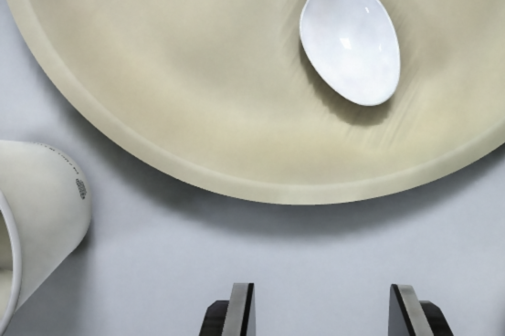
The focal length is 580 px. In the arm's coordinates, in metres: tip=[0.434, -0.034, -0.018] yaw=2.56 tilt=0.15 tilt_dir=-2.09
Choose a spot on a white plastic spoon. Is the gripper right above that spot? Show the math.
White plastic spoon: at (356, 49)
Spot straight below the gripper: (314, 252)
Gap right in the picture ≈ 0.018 m
Gap up in the picture ≈ 0.087 m
Picture right, in the arm's axes = (cos(yaw), sin(yaw)) = (cos(2.56), sin(2.56)) = (-0.836, 0.549)
Picture up, in the arm's axes = (-sin(yaw), cos(yaw)) = (-0.549, -0.836)
Move = gap right × picture right + gap up × picture up = 0.018 × (-0.836, 0.549) + 0.087 × (-0.549, -0.836) = (-0.063, -0.063) m
Goal = tip + move = (0.434, -0.034) + (-0.063, -0.063) = (0.371, -0.097) m
Distance to move = √((-0.063)² + (-0.063)²) = 0.089 m
Lined up (within 0.02 m)? 0.089 ≥ 0.02, so no
